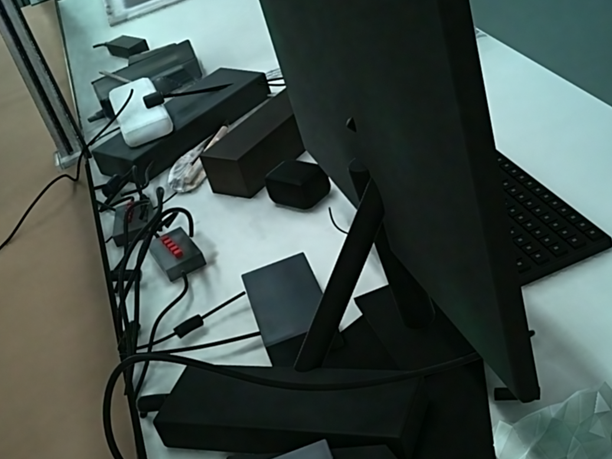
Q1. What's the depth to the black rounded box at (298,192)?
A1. 1.19 m

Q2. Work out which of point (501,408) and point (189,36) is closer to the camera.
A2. point (501,408)

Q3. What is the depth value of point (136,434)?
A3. 0.91 m

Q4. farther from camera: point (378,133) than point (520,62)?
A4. no

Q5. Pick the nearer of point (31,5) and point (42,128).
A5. point (42,128)

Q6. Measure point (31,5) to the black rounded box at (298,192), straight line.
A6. 1.67 m

